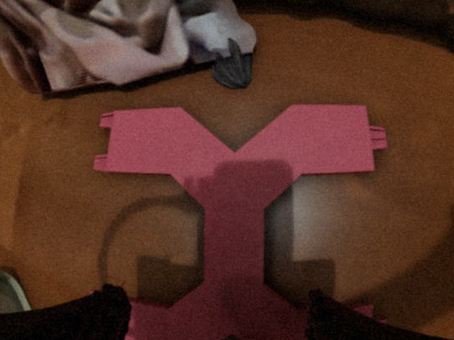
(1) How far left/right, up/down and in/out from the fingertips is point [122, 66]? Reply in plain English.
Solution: Head 6.7 centimeters to the left, 10.1 centimeters up and 8.2 centimeters forward.
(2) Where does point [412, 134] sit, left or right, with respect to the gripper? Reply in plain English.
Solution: Right, I think.
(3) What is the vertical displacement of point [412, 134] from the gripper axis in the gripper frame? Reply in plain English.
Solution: Moving 5.7 centimeters up aligns it.
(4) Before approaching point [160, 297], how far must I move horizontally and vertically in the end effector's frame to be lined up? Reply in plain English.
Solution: The alignment correction needed for point [160, 297] in the gripper's own frame is 3.8 centimeters to the left and 4.0 centimeters down.
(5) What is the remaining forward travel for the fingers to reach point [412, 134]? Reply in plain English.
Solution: That'd be 7.0 centimeters.
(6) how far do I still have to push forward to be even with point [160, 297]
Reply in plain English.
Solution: It's 4.7 centimeters.
